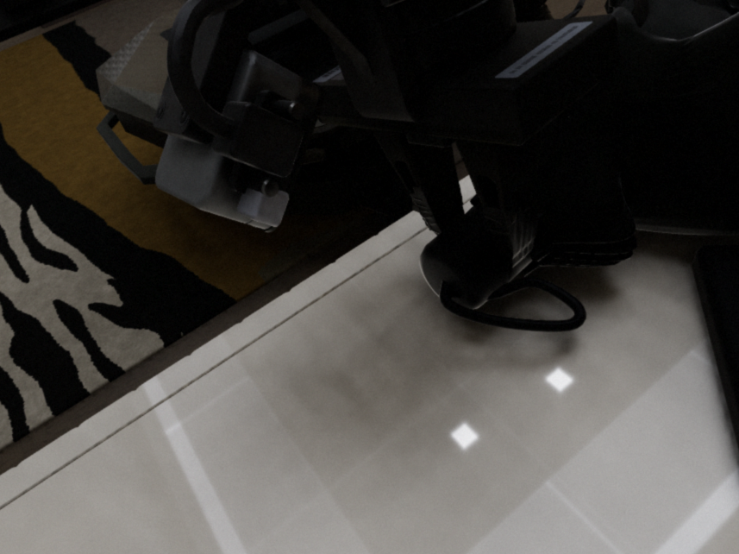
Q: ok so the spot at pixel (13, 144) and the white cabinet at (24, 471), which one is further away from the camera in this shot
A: spot at pixel (13, 144)
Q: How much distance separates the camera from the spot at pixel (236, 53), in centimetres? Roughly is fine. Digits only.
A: 13
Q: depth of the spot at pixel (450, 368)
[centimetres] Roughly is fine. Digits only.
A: 23
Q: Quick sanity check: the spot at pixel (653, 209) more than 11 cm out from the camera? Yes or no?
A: Yes.
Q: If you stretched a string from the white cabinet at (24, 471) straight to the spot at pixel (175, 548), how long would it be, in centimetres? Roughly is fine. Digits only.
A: 8
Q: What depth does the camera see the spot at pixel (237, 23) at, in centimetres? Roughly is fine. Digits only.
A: 13
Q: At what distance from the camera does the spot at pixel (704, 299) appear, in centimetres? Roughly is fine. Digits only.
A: 22
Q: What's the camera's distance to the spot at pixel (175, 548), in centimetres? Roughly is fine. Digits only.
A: 20
